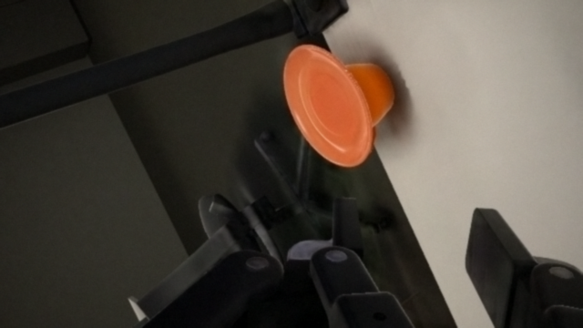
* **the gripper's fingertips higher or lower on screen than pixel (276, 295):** higher
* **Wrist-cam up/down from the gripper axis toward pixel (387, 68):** up
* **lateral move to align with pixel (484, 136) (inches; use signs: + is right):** 3
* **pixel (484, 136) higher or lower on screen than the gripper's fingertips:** higher
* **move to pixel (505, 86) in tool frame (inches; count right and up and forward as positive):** (3, 1, 6)
